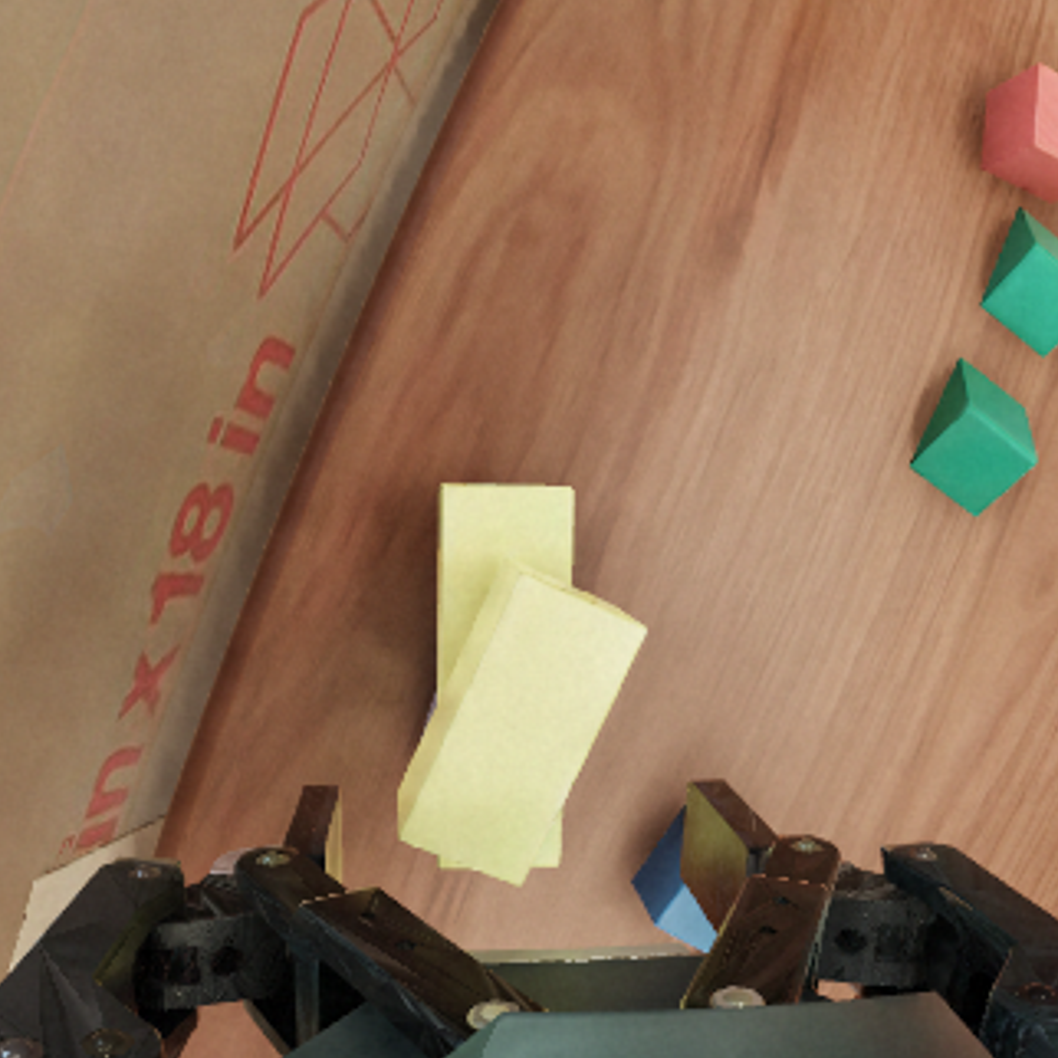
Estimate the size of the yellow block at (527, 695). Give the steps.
True span ≈ 6.1 cm
Opposite edges: (453, 860), (577, 588)
Span in pixels = sqrt((577 - 453)^2 + (860 - 588)^2) = 299 px
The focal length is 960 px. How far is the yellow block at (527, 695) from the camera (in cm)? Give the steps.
Distance from the camera = focal length * true span / span in pixels = 960 * 6.1 / 299 = 19.6 cm
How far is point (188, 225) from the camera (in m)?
0.18
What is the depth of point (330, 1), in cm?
18.7
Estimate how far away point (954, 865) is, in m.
0.13
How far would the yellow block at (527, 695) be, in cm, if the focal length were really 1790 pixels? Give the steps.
Distance from the camera = focal length * true span / span in pixels = 1790 * 6.1 / 299 = 36.5 cm
